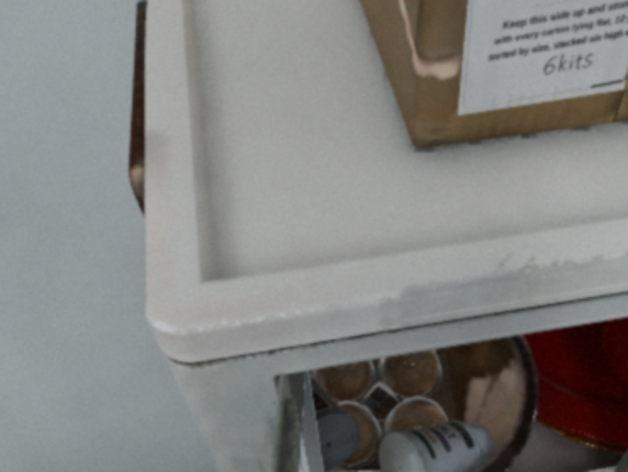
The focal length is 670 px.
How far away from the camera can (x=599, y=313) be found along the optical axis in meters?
0.249

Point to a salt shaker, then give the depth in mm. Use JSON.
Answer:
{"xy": [443, 457], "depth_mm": 383}

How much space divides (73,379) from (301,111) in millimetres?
614

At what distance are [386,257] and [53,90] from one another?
15.60 inches

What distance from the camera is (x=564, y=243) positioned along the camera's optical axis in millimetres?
234

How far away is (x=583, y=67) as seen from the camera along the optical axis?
10.47 inches

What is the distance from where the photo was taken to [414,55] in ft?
0.864

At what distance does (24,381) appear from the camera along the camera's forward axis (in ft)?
2.635

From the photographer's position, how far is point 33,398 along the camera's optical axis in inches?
32.68

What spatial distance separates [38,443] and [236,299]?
81.5 centimetres

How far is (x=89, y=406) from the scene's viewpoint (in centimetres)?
85.6

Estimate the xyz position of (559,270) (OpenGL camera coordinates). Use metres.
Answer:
(0.085, -0.012, -0.227)

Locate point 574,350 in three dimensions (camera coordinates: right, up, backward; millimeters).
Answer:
(209, -92, -517)

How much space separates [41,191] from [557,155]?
0.468 metres

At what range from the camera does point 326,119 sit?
1.026 feet
